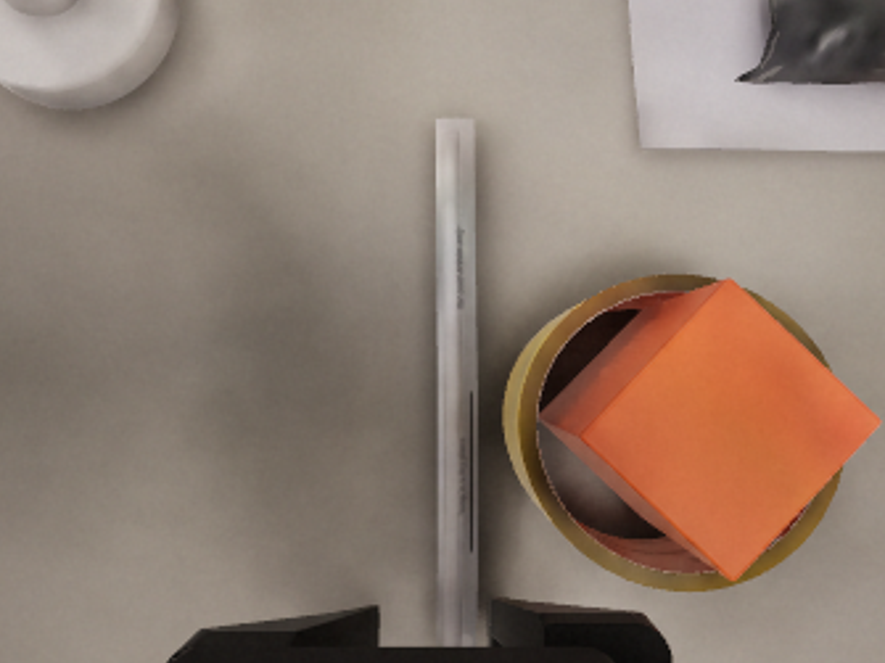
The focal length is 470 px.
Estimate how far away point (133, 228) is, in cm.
16.0
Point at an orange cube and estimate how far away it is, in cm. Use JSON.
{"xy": [714, 392], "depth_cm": 10.7}
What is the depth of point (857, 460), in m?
0.156
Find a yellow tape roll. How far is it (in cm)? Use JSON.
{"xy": [680, 563], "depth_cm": 13.2}
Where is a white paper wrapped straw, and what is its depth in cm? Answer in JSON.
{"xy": [463, 260], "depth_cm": 15.1}
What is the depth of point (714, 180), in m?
0.159
